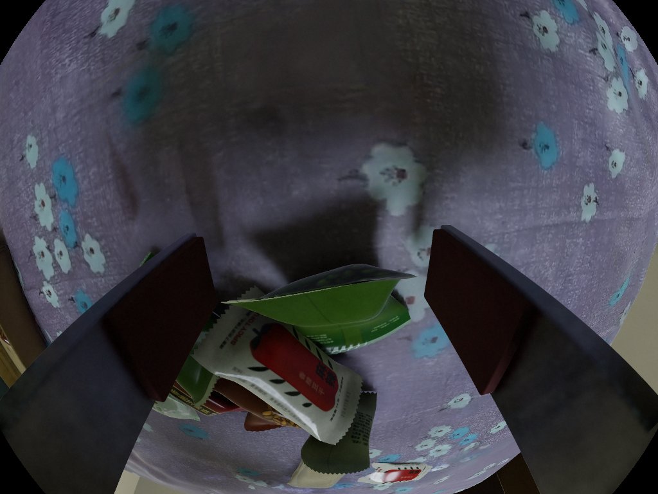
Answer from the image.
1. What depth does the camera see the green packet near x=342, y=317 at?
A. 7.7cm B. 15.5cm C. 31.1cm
A
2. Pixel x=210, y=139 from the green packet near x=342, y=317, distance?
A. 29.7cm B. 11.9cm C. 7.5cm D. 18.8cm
C
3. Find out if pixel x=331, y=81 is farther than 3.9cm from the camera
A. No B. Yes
B
